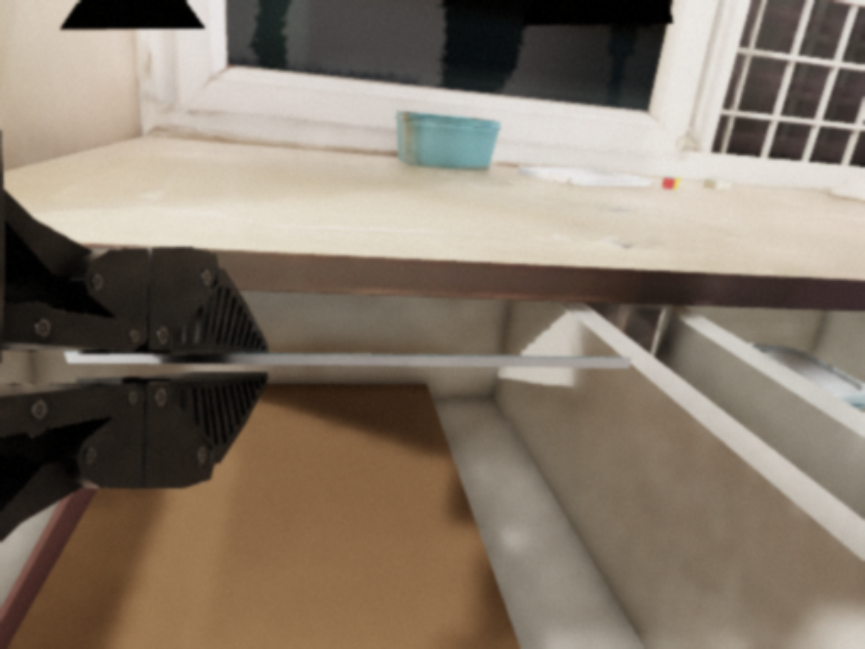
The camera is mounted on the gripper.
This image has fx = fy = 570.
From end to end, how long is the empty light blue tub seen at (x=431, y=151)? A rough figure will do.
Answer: It comes to about 13 cm.
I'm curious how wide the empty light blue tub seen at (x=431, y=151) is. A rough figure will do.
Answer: The empty light blue tub seen at (x=431, y=151): about 7 cm.
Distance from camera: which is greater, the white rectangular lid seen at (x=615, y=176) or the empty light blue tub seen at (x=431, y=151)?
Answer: The white rectangular lid is deeper.
